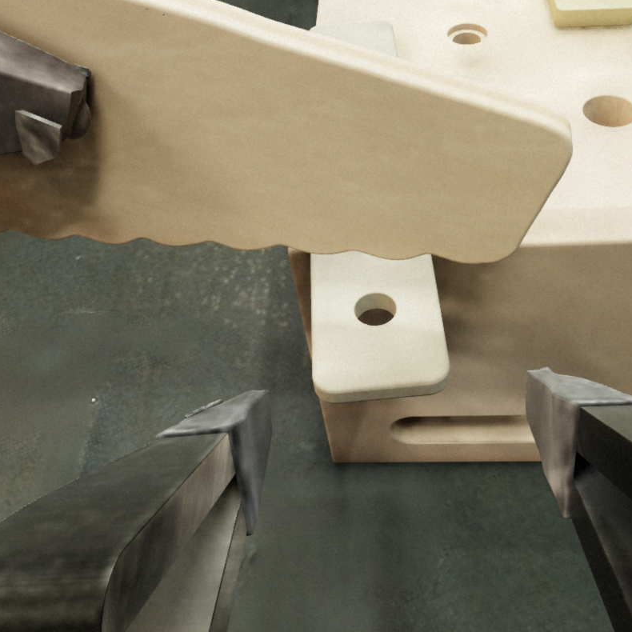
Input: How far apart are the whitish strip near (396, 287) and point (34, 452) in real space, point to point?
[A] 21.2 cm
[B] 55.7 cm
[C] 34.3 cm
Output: [A]
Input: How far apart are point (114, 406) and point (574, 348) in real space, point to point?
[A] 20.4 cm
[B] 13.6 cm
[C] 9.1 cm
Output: [A]
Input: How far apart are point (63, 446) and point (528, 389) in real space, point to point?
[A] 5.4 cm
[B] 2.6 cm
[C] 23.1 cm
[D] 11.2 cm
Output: [C]
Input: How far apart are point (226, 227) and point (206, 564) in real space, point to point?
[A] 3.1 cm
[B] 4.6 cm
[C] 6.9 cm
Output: [C]
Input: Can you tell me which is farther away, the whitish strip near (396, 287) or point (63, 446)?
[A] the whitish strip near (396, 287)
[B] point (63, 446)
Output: [B]
